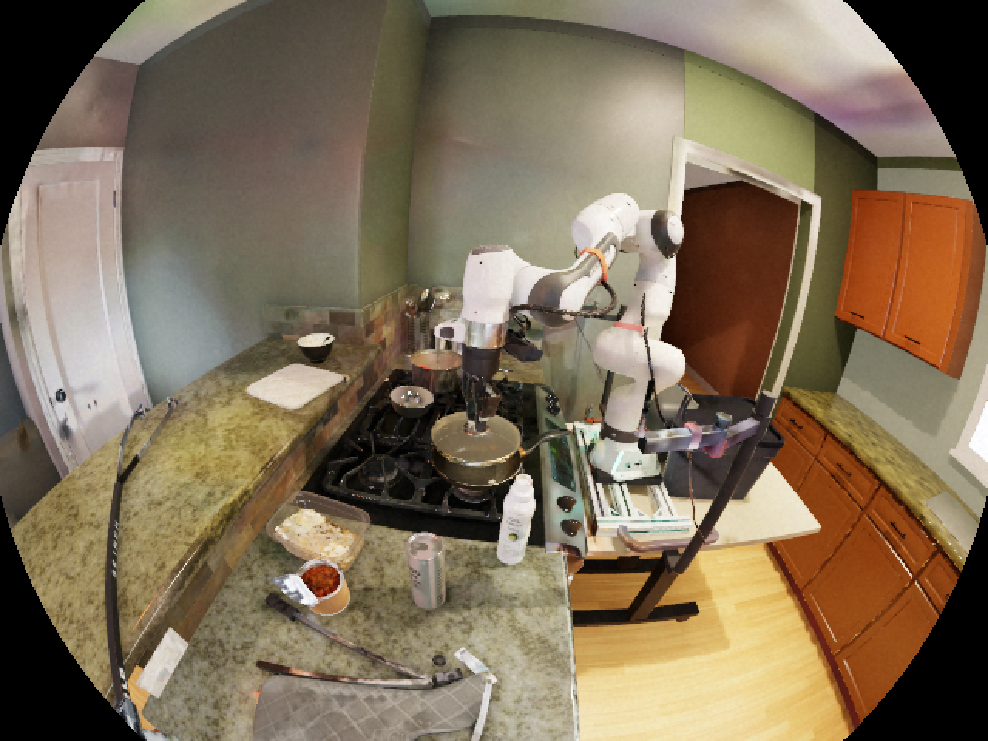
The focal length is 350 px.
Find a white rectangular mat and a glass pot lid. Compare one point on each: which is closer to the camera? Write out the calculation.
White rectangular mat: at (306, 383), depth ~ 81.5 cm
Glass pot lid: at (482, 450), depth ~ 67.4 cm
Depths: 67.4 < 81.5
Closer to the camera: glass pot lid
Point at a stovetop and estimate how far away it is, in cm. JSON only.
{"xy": [331, 474], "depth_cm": 73.3}
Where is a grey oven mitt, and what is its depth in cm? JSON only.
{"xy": [383, 720], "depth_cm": 28.3}
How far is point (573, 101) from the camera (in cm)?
117.9
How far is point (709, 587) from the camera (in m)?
1.350
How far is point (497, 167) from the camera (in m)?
1.327
